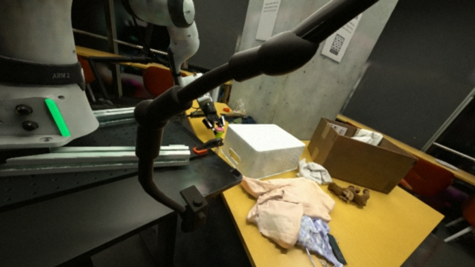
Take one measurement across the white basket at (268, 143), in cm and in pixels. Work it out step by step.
True size ≈ 44.7 cm
Edges: (220, 151), (302, 151)
Apparent size = 302 - 220 = 82 px
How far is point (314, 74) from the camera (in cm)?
110.6
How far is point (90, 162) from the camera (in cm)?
33.8
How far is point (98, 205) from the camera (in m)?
0.305
